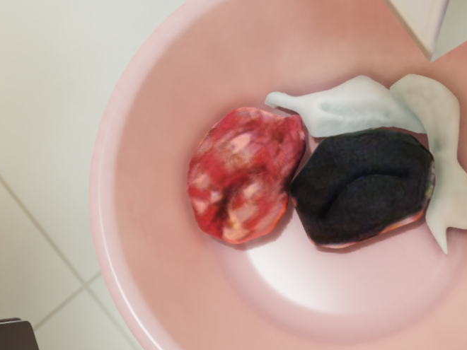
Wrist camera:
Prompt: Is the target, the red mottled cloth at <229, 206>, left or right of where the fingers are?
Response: left

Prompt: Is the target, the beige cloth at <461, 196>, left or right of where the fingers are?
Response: right

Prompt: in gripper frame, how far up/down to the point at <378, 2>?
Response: down 8.4 cm

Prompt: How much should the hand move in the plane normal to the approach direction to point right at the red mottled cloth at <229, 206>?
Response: left 6.6 cm / down 20.6 cm

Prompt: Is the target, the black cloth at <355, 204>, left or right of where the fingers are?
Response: right

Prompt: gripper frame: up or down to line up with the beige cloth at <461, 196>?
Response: down

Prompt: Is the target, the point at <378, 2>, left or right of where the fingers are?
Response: right

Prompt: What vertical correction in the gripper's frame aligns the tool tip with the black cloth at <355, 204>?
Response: down 20.5 cm

